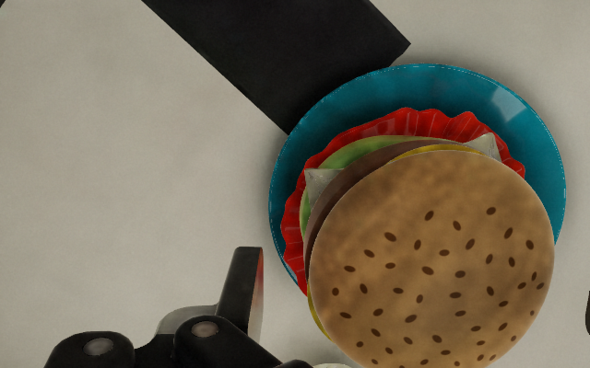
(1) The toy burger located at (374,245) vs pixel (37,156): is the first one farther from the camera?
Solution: nope
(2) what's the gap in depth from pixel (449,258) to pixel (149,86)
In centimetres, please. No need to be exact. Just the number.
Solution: 6
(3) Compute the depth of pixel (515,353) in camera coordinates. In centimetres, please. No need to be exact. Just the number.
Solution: 23
